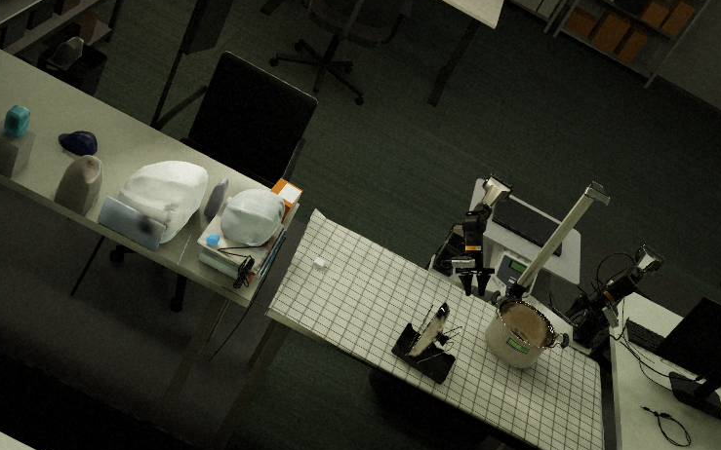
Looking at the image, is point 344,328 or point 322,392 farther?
point 322,392

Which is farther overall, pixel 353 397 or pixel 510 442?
pixel 353 397

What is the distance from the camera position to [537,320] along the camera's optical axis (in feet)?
10.481

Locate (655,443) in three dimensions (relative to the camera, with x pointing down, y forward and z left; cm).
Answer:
(76.6, 312.2, -103.0)

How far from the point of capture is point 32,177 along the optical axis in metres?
2.755

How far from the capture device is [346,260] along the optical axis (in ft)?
10.285

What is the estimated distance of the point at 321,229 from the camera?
10.522 feet

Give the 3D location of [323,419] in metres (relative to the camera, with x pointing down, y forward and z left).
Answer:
(0.776, 3.568, 0.148)

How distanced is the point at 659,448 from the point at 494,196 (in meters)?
1.063

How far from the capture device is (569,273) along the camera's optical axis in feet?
11.854

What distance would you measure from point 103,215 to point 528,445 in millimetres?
1506

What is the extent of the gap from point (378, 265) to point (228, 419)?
29.64 inches

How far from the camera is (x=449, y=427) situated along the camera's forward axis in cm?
371.9

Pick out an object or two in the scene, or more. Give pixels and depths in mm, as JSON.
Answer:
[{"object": "silver pot lid", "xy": [424, 341], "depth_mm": 2768}, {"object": "white bag", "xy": [177, 188], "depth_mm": 2733}, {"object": "cooking pot", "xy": [520, 323], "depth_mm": 3233}, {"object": "black rack", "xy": [428, 364], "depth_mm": 2904}]

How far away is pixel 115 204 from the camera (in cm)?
268.0

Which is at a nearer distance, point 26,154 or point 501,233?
point 26,154

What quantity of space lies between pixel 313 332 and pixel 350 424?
95.0cm

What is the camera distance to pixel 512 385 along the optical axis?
301.8 cm
